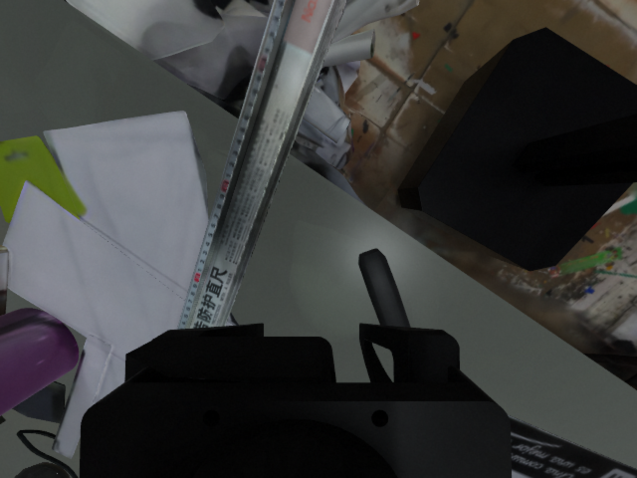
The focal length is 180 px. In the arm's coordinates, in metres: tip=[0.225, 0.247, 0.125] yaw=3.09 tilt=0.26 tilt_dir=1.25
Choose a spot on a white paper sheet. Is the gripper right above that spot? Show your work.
White paper sheet: pixel (53, 239)
Going straight down, the gripper lands at: (316, 298)
Error right in the image ≈ -0.281 m
Error up in the image ≈ 0.060 m
Image right, in the arm's axes = (cos(yaw), sin(yaw)) = (cos(3.09), sin(3.09)) = (-0.999, 0.052)
Image up, in the arm's axes = (-sin(yaw), cos(yaw)) = (-0.052, -0.999)
Move = error right * image right + error up * image up = -0.281 * (-0.999, 0.052) + 0.060 * (-0.052, -0.999) = (0.278, -0.075) m
Target = tip + move = (0.225, 0.247) + (0.278, -0.075) = (0.503, 0.172) m
Distance to move = sqrt(0.278^2 + (-0.075)^2) = 0.288 m
Lined up (within 0.02 m)? 0.288 >= 0.02, so no
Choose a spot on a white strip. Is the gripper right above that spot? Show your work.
White strip: pixel (87, 361)
Going straight down, the gripper lands at: (316, 298)
Error right in the image ≈ -0.287 m
Error up in the image ≈ -0.097 m
Image right, in the arm's axes = (cos(yaw), sin(yaw)) = (cos(3.09), sin(3.09)) = (-0.999, 0.052)
Image up, in the arm's axes = (-sin(yaw), cos(yaw)) = (-0.052, -0.999)
Move = error right * image right + error up * image up = -0.287 * (-0.999, 0.052) + (-0.097) * (-0.052, -0.999) = (0.292, 0.082) m
Target = tip + move = (0.225, 0.247) + (0.292, 0.082) = (0.517, 0.329) m
Distance to move = sqrt(0.292^2 + 0.082^2) = 0.303 m
Lined up (within 0.02 m)? 0.303 >= 0.02, so no
